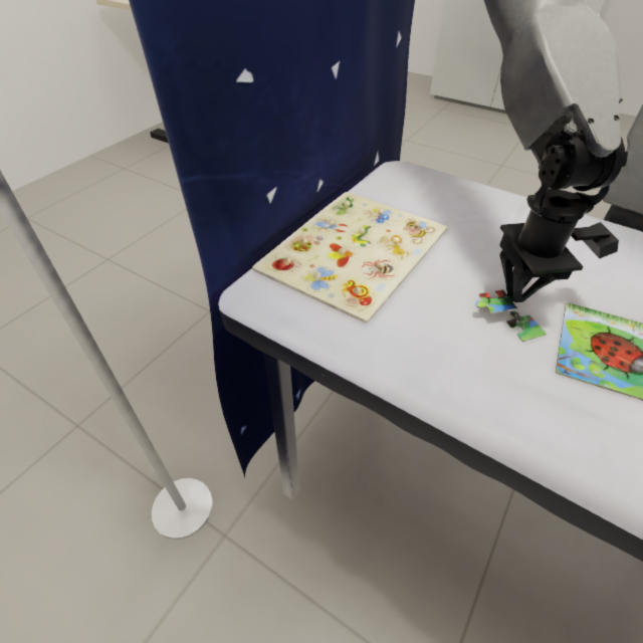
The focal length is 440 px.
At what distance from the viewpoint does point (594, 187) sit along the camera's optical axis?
19.86 inches

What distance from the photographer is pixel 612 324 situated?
65.9 centimetres

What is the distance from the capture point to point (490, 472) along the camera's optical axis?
0.537 metres

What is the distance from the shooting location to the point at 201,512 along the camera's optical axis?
118.6 centimetres

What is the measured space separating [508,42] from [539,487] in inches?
20.60

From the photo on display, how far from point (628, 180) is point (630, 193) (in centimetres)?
2.7

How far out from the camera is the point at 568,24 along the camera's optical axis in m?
0.483

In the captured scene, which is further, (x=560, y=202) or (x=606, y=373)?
(x=606, y=373)

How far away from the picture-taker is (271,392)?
87.1 centimetres

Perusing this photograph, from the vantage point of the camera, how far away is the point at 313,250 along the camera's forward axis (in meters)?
0.777

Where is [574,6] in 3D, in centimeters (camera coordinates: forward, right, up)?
(49.1, 28.0, 34.9)

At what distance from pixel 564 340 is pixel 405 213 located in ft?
1.225

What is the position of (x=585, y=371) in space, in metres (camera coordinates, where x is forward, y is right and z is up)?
(0.598, 0.355, -0.067)

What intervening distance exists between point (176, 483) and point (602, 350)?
1.092 meters

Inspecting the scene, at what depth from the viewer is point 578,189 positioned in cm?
52.5

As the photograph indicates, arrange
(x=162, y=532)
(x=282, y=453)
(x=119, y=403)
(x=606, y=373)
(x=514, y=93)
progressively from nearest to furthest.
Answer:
1. (x=514, y=93)
2. (x=606, y=373)
3. (x=119, y=403)
4. (x=282, y=453)
5. (x=162, y=532)

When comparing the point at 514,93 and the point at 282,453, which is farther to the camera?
the point at 282,453

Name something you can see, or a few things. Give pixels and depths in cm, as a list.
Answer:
- wooden insect peg puzzle board (316,259): 76.0 cm
- ladybug puzzle board (612,382): 58.6 cm
